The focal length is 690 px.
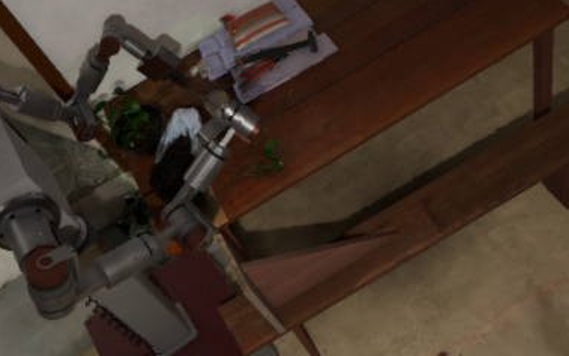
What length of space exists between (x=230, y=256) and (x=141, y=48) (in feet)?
2.49

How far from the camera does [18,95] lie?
7.218ft

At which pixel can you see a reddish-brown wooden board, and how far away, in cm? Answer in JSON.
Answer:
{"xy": [290, 272], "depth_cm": 235.2}

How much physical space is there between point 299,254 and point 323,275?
0.21 metres

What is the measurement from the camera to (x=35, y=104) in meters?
2.21

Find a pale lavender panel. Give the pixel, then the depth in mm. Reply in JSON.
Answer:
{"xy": [293, 14], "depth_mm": 2726}

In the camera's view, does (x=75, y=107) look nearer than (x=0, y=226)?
No

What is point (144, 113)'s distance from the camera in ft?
8.12

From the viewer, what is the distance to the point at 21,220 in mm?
1711

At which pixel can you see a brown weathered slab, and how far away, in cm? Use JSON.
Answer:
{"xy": [245, 280], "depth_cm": 213.1}

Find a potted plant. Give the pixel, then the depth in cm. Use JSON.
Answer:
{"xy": [147, 129], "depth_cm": 253.8}

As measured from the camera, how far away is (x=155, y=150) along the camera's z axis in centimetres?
253.6

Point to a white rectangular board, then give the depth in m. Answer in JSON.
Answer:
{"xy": [248, 93], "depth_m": 2.570}

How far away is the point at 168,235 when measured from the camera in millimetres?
1827

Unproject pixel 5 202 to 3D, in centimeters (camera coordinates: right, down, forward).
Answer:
(-69.6, 6.0, 173.0)

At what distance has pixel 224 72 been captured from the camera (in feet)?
8.75

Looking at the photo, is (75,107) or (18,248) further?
(75,107)

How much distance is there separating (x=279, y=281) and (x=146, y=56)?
886 millimetres

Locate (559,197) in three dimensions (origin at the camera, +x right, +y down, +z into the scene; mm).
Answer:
(1128, 80, 2854)

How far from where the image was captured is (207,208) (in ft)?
7.67

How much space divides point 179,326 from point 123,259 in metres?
0.94

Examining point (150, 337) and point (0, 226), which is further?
point (150, 337)
